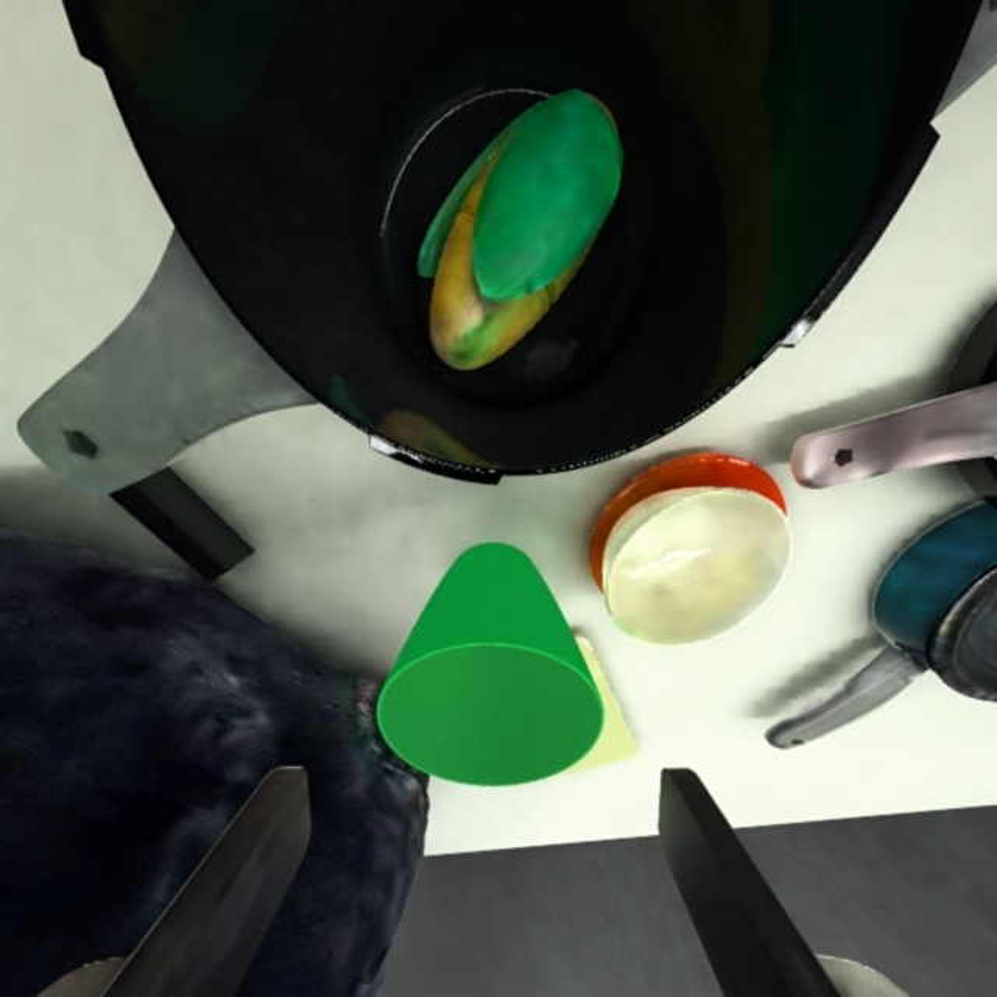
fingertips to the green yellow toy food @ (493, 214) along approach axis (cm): 1.0
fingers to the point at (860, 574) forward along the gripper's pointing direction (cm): 9.2
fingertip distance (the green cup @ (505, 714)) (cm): 6.1
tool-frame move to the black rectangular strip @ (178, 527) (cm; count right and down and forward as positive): (-14.8, -4.9, 6.3)
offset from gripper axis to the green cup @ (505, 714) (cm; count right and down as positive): (0.7, 3.5)
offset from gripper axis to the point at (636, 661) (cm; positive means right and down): (9.7, 5.4)
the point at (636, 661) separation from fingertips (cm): 15.8
